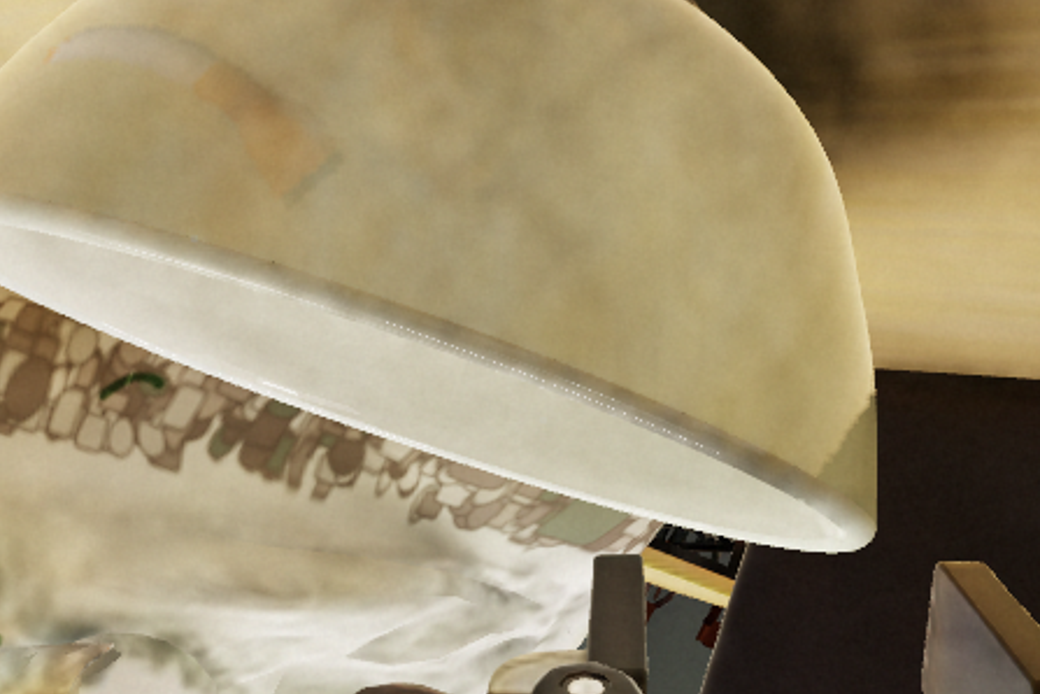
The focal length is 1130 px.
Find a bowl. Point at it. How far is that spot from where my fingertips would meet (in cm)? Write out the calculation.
Where the fingertips would meet: pixel (781, 610), depth ≈ 17.0 cm
Bowl: pixel (298, 133), depth ≈ 9.8 cm
Forward = object depth − fingertip depth = 9.8 − 17.0 = -7.2 cm
Right of the fingertips ≈ -5.5 cm
Down from the fingertips ≈ -5.3 cm
Straight-line distance = √(forward² + right² + down²) = √((-7.2)² + (-5.5)² + (-5.3)²) = 10.5 cm
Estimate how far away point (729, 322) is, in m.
0.107
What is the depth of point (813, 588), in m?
0.284
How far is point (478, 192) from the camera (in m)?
0.098
